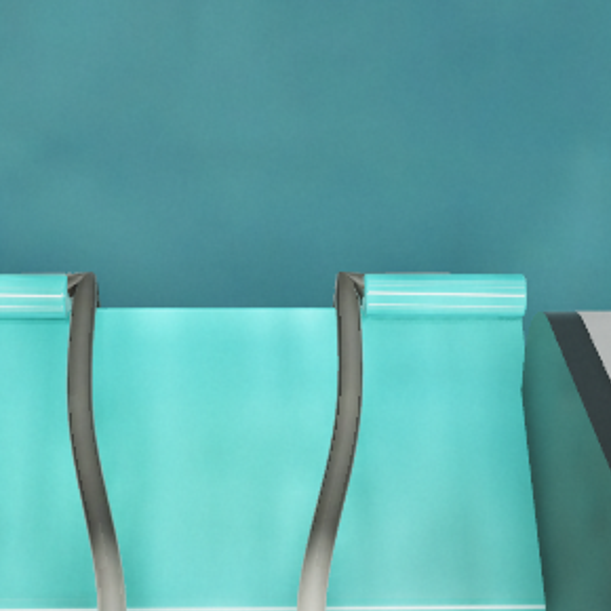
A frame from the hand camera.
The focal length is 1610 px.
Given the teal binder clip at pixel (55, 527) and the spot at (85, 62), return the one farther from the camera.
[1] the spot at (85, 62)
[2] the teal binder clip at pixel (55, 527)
1
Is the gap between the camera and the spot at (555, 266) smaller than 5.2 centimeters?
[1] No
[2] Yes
1
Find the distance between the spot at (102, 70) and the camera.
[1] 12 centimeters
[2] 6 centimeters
1
